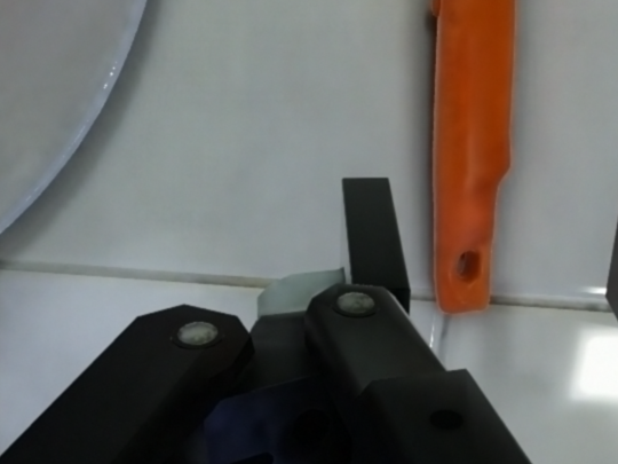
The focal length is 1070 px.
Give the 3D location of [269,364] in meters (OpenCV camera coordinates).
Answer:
(-0.005, 0.015, 0.122)

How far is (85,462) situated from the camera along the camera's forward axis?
0.098 meters

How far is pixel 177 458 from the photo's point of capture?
4.85 inches

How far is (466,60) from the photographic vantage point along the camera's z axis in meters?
0.237

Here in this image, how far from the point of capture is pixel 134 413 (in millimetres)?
105

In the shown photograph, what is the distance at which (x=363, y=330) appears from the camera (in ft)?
0.395

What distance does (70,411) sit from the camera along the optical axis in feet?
0.347

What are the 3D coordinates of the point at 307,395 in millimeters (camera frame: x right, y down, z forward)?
(0, 19, 121)

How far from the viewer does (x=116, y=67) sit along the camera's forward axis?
0.226 m

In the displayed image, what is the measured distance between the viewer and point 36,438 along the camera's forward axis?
102 mm

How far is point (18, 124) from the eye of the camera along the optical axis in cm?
23.1
